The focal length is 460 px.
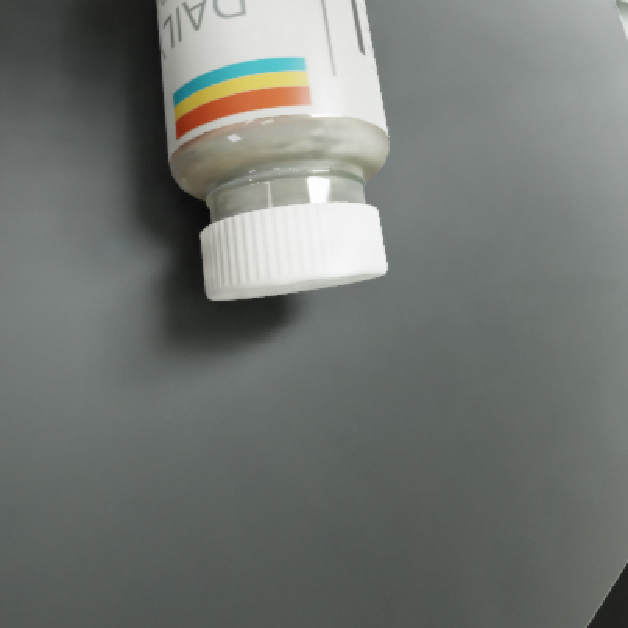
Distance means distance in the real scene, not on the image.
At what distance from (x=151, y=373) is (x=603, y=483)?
19.1 centimetres

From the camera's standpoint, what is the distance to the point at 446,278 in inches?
6.55

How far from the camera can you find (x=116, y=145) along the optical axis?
0.354 ft

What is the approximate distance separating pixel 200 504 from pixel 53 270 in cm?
6.1

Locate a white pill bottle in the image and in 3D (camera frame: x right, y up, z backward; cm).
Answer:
[293,45], at (-0.4, 5.1, -7.8)

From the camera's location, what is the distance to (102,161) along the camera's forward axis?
0.349ft

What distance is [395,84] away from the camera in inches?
6.32

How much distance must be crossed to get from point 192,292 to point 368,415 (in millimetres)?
63

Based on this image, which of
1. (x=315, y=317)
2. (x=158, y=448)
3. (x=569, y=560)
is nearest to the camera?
(x=158, y=448)

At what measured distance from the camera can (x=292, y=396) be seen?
13.0cm

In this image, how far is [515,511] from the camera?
17.4 cm

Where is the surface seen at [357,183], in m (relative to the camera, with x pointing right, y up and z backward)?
(0.010, 0.029, -0.095)

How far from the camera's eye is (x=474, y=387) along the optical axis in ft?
0.555

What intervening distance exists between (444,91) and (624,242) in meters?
0.148

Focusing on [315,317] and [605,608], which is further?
[605,608]

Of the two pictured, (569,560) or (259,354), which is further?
(569,560)

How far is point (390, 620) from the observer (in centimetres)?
14.3

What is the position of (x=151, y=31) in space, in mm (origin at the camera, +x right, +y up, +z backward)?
(-44, 77, -113)
